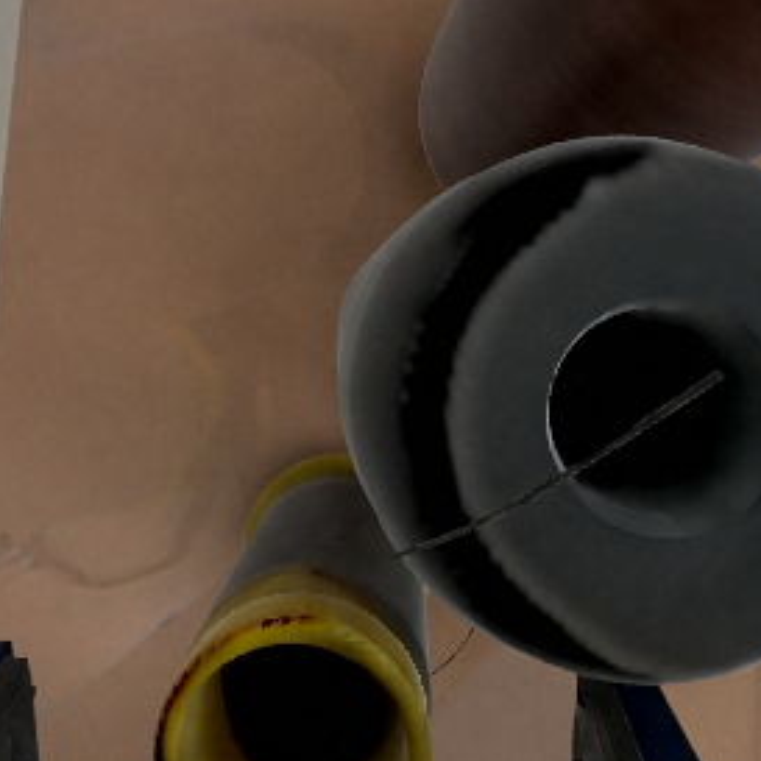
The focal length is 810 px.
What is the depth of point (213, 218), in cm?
16.2
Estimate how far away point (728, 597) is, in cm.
4.2
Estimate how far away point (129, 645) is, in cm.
15.9
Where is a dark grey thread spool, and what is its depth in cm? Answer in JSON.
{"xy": [539, 388], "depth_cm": 4.2}
